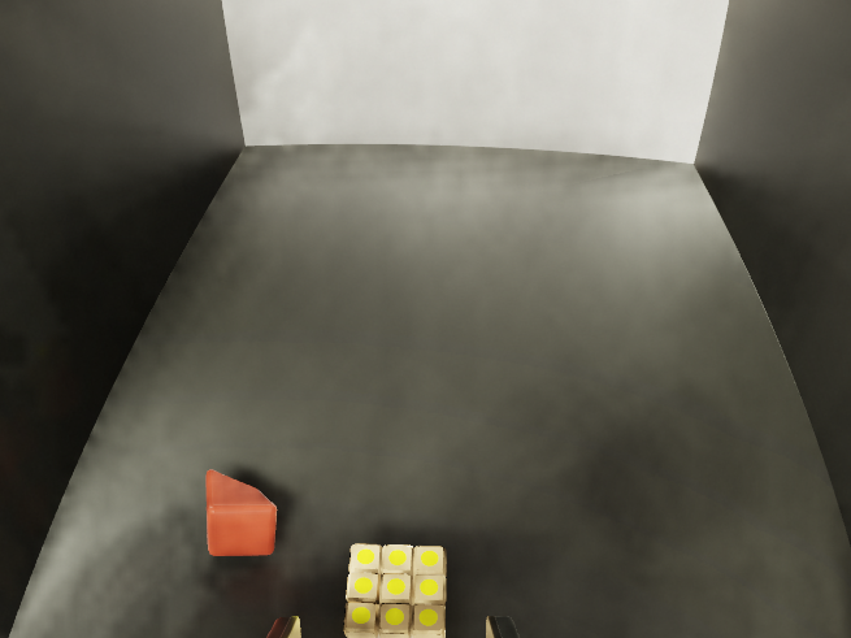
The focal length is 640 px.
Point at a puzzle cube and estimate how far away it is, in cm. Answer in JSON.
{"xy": [396, 581], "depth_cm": 19.1}
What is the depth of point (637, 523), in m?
0.236
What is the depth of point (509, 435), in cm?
26.8
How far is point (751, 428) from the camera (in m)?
0.265
